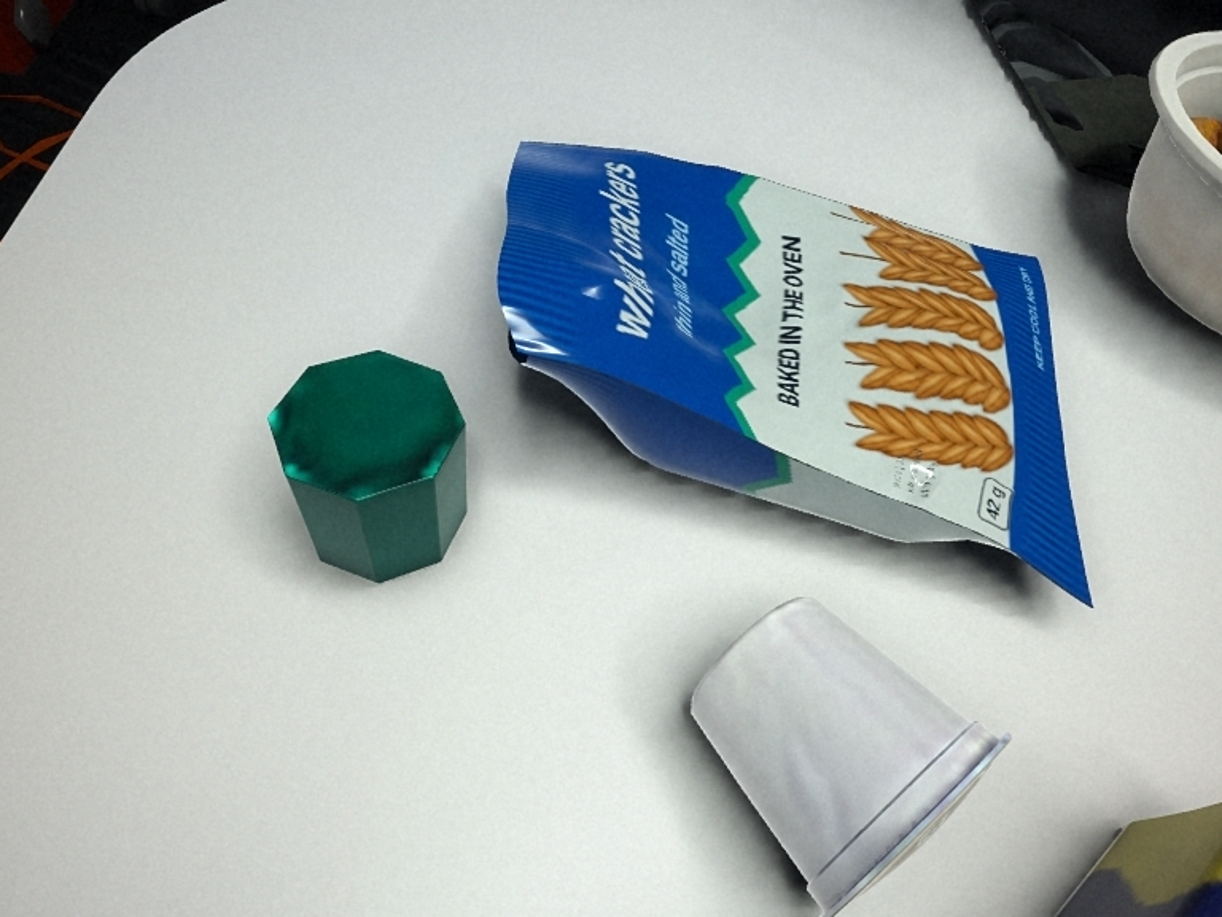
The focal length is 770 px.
| spatial distance the green block near (390,500) to the small white cup near (799,709) | 8.9 cm. |
| true length of the green block | 5.2 cm. |
| the green block span across | 3.6 cm. |
| the small white cup depth from viewpoint | 14.1 cm. |
| depth at the green block | 15.5 cm. |
